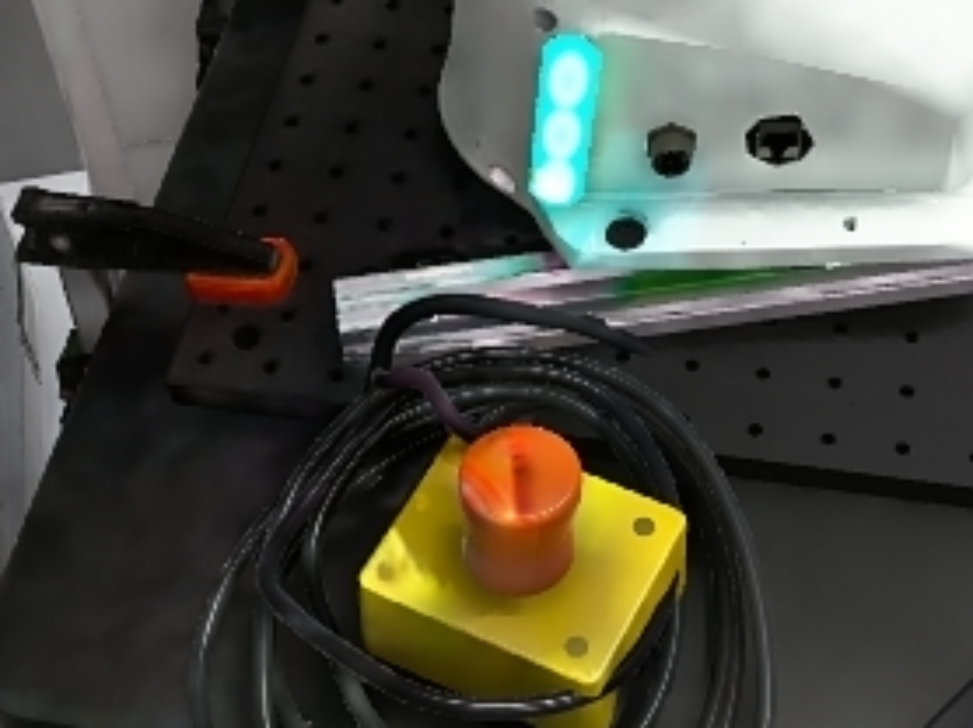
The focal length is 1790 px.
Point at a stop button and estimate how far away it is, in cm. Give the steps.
Position in the image: (488, 533)
Edges: (403, 509), (629, 649)
Size in pixels = sqrt((629 - 403)^2 + (649 - 509)^2) = 266 px
Physical size: about 8.4 cm
Distance = focal length * physical size / size in pixels = 1790 * 8.4 / 266 = 56.5 cm
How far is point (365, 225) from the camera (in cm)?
69.8
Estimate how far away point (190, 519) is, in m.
0.639
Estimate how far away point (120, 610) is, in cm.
61.8
